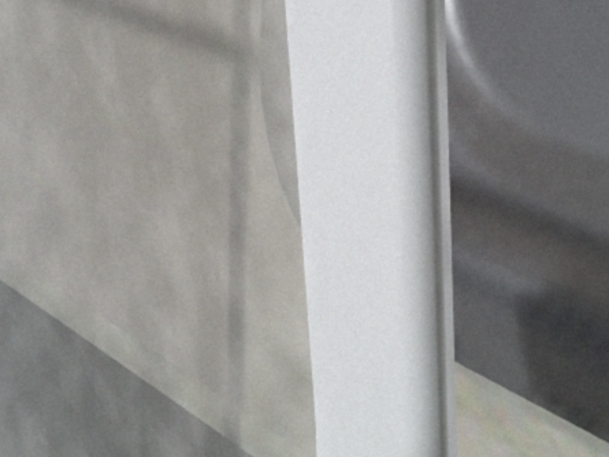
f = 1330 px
**Question:** Tell me how far into the scene point (301, 121) sits, measured from the camera. Tell me briefly.
**Answer:** Depth: 0.06 m.

**Question:** In this picture, how far from the camera is point (333, 445)? Tell me briefly.
**Answer:** Point (333, 445) sits about 0.06 m away.

**Question:** Give the depth of point (333, 316) relative to the camera. Tell me briefly.
**Answer:** I'd estimate 0.06 m.

**Question:** What's the z-distance of point (371, 177) from the camera? Tell me briefly.
**Answer:** Point (371, 177) sits about 0.05 m away.

**Question:** what depth is point (371, 253) at
Tell me briefly.
**Answer:** It's roughly 0.05 m from the lens.

**Question:** At what distance from the camera does point (448, 281) appear? Tell me briefly.
**Answer:** The camera is 0.06 m from point (448, 281).

**Question:** What's the camera's distance to point (351, 219)? Tell me briefly.
**Answer:** Somewhere near 0.06 m.

